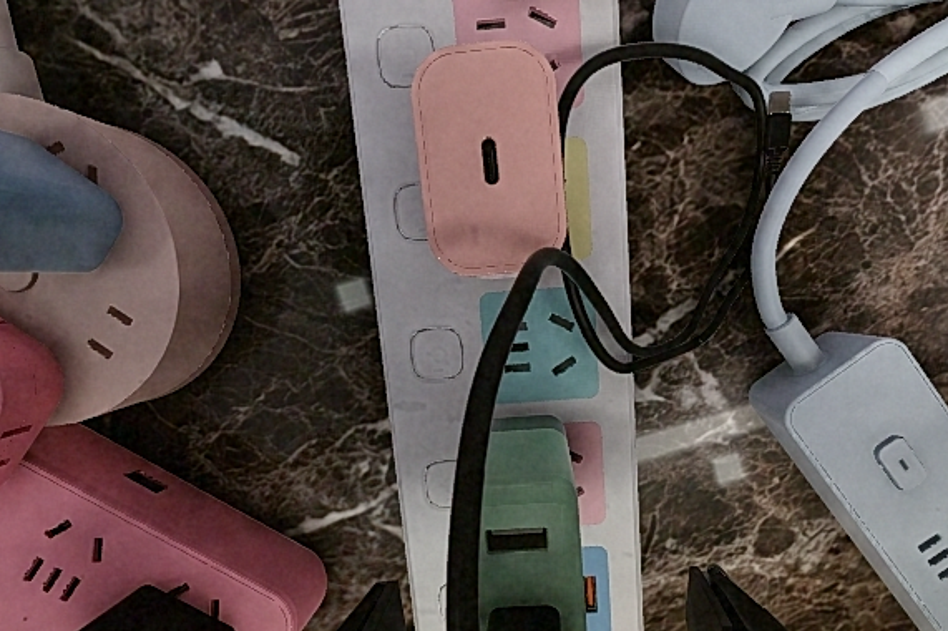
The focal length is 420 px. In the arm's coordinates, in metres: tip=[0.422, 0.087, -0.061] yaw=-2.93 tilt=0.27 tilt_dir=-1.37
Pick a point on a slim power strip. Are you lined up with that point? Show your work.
Slim power strip: at (915, 485)
Where the gripper would land: (538, 514)
Offset right in the picture ~ 0.121 m
Offset up in the picture ~ -0.005 m, ignoring height (the point only appears above the landing spot because of the viewpoint)
Picture right, in the arm's axes = (cos(yaw), sin(yaw)) = (cos(-2.93), sin(-2.93)) = (-0.978, -0.210)
Picture up, in the arm's axes = (-sin(yaw), cos(yaw)) = (0.210, -0.978)
Move = offset right * picture right + offset up * picture up = 0.121 * (-0.978, -0.210) + (-0.005) * (0.210, -0.978) = (-0.119, -0.021) m
Goal = tip + move = (0.422, 0.087) + (-0.119, -0.021) = (0.303, 0.066) m
Distance to move = sqrt((-0.119)**2 + (-0.021)**2) = 0.121 m
Lined up (within 0.02 m)? 0.121 >= 0.02, so no
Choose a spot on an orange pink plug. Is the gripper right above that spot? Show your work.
Orange pink plug: at (502, 97)
Where the gripper would land: (538, 514)
Offset right in the picture ~ -0.003 m
Offset up in the picture ~ 0.100 m
Picture right, in the arm's axes = (cos(yaw), sin(yaw)) = (cos(-2.93), sin(-2.93)) = (-0.978, -0.210)
Picture up, in the arm's axes = (-sin(yaw), cos(yaw)) = (0.210, -0.978)
Move = offset right * picture right + offset up * picture up = -0.003 * (-0.978, -0.210) + 0.100 * (0.210, -0.978) = (0.024, -0.097) m
Goal = tip + move = (0.422, 0.087) + (0.024, -0.097) = (0.446, -0.010) m
Distance to move = sqrt(0.024**2 + (-0.097)**2) = 0.100 m
Lined up (within 0.02 m)? 0.100 >= 0.02, so no
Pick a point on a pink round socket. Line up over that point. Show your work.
Pink round socket: at (110, 349)
Where the gripper would land: (538, 514)
Offset right in the picture ~ -0.130 m
Offset up in the picture ~ 0.050 m
Picture right, in the arm's axes = (cos(yaw), sin(yaw)) = (cos(-2.93), sin(-2.93)) = (-0.978, -0.210)
Picture up, in the arm's axes = (-sin(yaw), cos(yaw)) = (0.210, -0.978)
Move = offset right * picture right + offset up * picture up = -0.130 * (-0.978, -0.210) + 0.050 * (0.210, -0.978) = (0.138, -0.022) m
Goal = tip + move = (0.422, 0.087) + (0.138, -0.022) = (0.560, 0.065) m
Distance to move = sqrt(0.138**2 + (-0.022)**2) = 0.140 m
Lined up before the move (within 0.02 m)? 0.140 >= 0.02, so no
